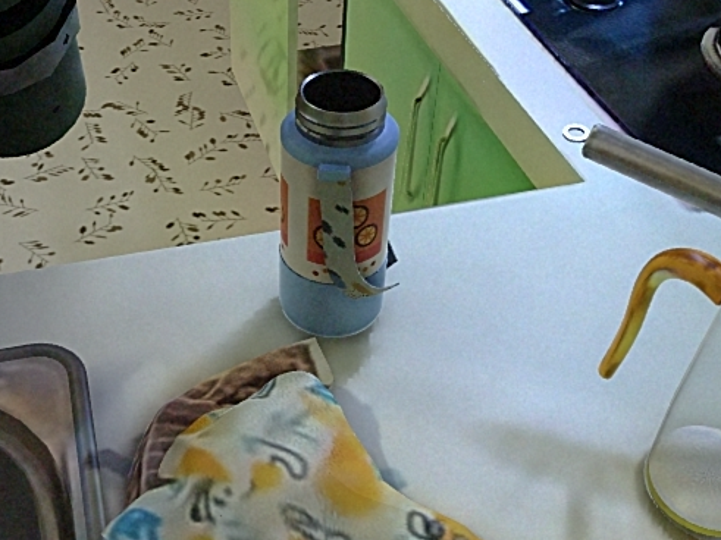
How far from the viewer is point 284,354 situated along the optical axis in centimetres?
63.4

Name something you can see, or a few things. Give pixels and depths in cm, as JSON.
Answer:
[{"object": "yellow print dish cloth", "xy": [270, 484], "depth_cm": 52.5}]

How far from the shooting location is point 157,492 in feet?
1.697

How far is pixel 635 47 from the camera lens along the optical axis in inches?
37.55

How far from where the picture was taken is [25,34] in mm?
275

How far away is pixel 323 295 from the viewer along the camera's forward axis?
24.51 inches

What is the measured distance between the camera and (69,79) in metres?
0.316

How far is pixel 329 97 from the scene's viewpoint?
59.0 cm

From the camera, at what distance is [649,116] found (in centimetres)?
86.5

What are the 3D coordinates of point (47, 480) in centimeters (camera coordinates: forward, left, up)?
(56.4, 18.5, -12.4)
